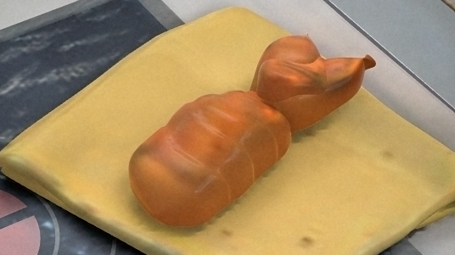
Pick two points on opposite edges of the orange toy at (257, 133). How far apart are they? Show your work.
True size ≈ 2.4 cm
Endpoints: (222, 93), (280, 159)
Size in the image = sqrt((280 - 222)^2 + (159 - 93)^2) = 88 px
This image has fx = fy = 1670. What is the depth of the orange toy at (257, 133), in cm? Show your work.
Depth = focal length * true size / size in the image = 1670 * 2.4 / 88 = 45.5 cm
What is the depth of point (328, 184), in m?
0.44
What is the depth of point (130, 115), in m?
0.46
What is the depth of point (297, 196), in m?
0.44
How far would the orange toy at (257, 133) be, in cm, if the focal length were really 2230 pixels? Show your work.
Depth = focal length * true size / size in the image = 2230 * 2.4 / 88 = 60.8 cm
